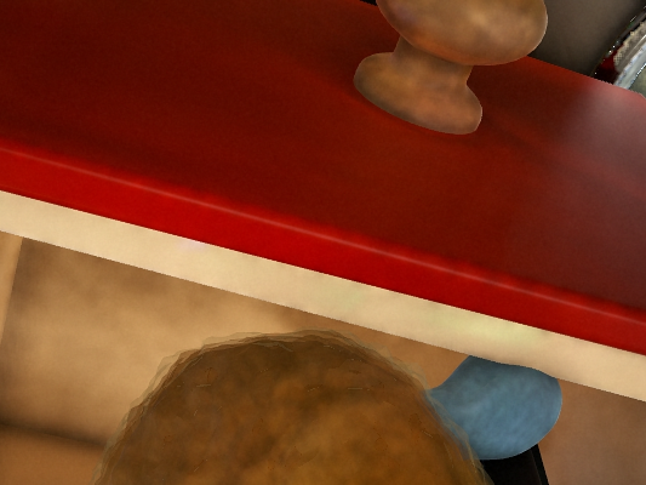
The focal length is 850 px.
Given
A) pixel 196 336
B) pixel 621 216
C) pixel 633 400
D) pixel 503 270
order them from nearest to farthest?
pixel 503 270
pixel 621 216
pixel 633 400
pixel 196 336

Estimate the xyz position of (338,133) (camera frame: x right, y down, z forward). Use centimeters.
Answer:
(0.2, -1.2, 9.8)

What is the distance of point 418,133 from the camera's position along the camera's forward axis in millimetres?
107

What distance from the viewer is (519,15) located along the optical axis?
102 mm

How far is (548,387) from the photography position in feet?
0.29

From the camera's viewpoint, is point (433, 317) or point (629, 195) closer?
point (433, 317)

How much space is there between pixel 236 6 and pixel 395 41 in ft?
0.09

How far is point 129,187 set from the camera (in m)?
0.07

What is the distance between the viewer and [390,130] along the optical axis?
105mm

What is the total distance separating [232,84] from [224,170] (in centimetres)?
2.2

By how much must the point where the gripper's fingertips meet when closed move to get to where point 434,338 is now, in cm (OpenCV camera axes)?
(1.0, -1.7, -1.9)

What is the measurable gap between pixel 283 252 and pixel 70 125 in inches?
0.90

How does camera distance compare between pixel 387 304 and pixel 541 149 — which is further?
pixel 541 149

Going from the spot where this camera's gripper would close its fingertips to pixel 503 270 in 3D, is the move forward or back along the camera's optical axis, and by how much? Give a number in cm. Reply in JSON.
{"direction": "back", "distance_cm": 2.2}

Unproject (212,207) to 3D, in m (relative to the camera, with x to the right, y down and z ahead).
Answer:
(-0.010, -0.003, 0.076)

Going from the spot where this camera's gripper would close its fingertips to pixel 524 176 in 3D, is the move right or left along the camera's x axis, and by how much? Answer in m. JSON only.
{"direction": "right", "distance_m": 0.024}

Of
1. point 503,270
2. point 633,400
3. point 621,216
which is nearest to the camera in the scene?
point 503,270

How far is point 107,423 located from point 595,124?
132mm

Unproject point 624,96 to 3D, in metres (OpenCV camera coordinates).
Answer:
(0.056, -0.027, 0.161)

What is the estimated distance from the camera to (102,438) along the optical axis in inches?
8.10

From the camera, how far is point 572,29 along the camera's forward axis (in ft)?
0.56

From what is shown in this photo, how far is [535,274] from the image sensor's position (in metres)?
0.09

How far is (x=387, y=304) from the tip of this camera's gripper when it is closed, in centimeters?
3.0

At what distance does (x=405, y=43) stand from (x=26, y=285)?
0.354 feet

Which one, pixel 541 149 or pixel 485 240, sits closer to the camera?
pixel 485 240

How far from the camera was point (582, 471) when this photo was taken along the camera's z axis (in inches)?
5.76

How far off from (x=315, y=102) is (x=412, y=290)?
32 millimetres
